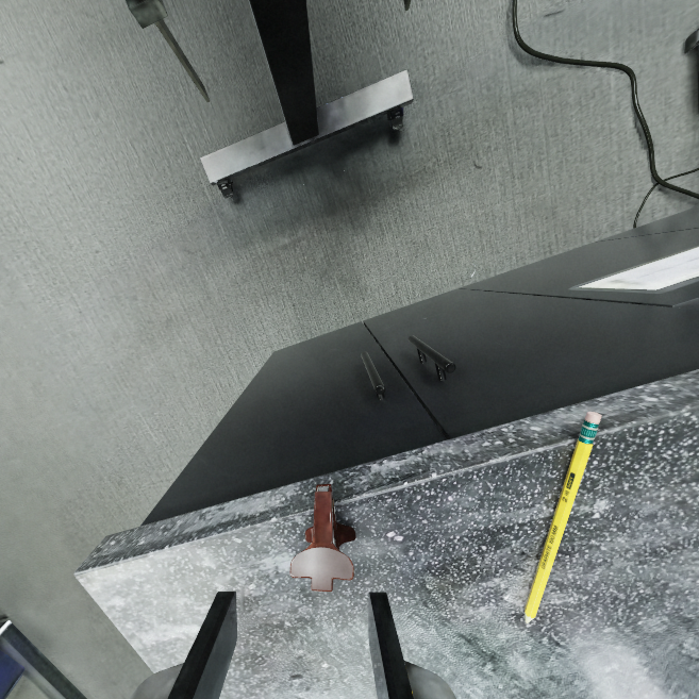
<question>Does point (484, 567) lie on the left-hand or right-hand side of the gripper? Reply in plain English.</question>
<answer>Relative to the gripper, point (484, 567) is on the right.</answer>
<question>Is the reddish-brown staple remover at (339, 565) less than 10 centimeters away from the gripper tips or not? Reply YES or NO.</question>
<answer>YES</answer>
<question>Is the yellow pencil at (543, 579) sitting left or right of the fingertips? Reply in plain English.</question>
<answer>In this image, the yellow pencil at (543, 579) sits on the gripper's right.</answer>
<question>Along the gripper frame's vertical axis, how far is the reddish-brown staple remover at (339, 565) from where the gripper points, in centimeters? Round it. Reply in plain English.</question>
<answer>The up/down move of the end effector in its own frame that lines it up with the reddish-brown staple remover at (339, 565) is 2 centimeters down.</answer>
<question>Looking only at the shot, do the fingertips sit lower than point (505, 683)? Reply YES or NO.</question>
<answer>NO.</answer>
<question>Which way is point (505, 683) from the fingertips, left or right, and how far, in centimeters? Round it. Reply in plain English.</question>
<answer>The left/right displacement of point (505, 683) relative to the tool tip is 17 centimeters to the right.</answer>
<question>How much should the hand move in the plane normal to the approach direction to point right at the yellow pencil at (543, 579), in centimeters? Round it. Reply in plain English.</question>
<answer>The sideways and vertical offset from the gripper's axis to the yellow pencil at (543, 579) is 17 centimeters to the right and 6 centimeters down.</answer>
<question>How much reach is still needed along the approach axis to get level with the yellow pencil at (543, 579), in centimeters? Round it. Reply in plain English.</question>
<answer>In the pointing direction, the distance still to close between the jaws and the yellow pencil at (543, 579) is 9 centimeters.</answer>
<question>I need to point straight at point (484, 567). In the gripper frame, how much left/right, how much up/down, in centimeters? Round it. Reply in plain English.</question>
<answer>Aligning the claw with point (484, 567) in the tool frame takes 13 centimeters to the right and 6 centimeters down.</answer>
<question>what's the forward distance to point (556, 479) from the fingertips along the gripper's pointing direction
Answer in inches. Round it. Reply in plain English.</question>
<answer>For the fingertips to be even with point (556, 479), the arm must advance 3 inches.</answer>
